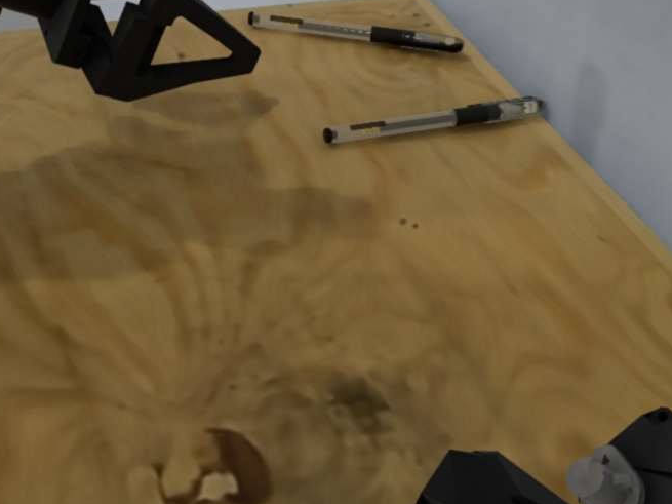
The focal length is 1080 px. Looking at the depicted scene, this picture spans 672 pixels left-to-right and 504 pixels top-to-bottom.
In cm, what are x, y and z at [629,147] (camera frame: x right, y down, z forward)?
(16.7, -6.0, 61.3)

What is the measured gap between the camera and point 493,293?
55.2 centimetres

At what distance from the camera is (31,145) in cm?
62.0

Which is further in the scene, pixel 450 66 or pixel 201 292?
pixel 450 66

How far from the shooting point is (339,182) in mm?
617

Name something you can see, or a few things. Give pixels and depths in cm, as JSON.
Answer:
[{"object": "clear pen", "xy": [329, 28], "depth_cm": 74.1}]

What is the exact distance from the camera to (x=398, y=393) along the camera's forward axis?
0.492 metres

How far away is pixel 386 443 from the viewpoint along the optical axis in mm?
468

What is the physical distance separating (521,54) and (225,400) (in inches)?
13.41

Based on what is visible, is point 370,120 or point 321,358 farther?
point 370,120

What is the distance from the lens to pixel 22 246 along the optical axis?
1.808 ft

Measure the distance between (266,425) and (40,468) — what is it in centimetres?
9.5

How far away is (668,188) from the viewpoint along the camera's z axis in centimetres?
58.7

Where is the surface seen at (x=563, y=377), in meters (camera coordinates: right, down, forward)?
(0.108, 0.059, 0.509)

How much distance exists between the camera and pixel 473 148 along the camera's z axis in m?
0.656

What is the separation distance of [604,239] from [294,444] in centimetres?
23.0

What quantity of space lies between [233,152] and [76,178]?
3.54 inches

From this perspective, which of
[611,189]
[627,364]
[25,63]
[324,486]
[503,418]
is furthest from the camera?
[25,63]
